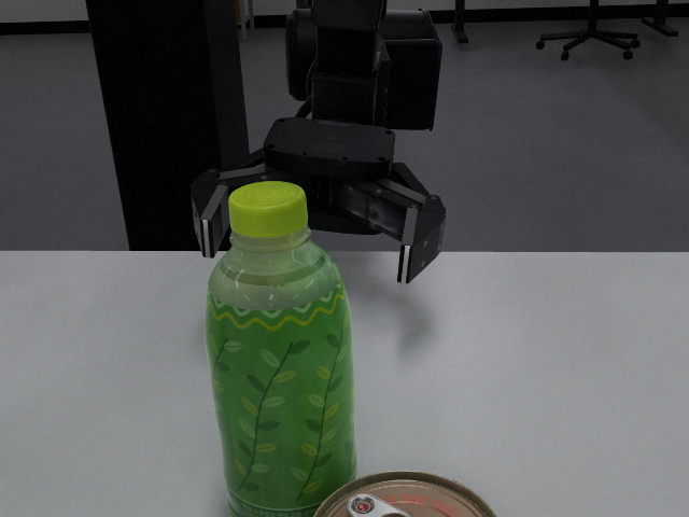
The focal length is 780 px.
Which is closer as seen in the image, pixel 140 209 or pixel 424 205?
pixel 424 205

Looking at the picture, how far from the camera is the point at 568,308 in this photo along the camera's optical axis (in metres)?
0.51

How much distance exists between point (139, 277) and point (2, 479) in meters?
0.22

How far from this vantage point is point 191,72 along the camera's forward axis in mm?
982

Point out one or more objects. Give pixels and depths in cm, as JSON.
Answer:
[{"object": "green bottle", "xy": [272, 353], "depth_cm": 29.5}]

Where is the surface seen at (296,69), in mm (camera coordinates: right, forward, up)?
(-39, 631, 153)

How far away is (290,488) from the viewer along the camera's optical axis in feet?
1.06

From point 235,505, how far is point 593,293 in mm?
299

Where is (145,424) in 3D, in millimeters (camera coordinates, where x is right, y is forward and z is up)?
(-107, 420, -89)

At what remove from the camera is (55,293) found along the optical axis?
0.56 metres

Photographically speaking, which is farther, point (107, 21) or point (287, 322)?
point (107, 21)

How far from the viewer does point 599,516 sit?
0.35 m

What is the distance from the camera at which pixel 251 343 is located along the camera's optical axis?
0.966 feet

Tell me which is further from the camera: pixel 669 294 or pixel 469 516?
pixel 669 294

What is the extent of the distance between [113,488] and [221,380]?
0.11 m

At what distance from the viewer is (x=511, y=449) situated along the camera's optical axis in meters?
0.39

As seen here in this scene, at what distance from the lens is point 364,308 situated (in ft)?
1.72
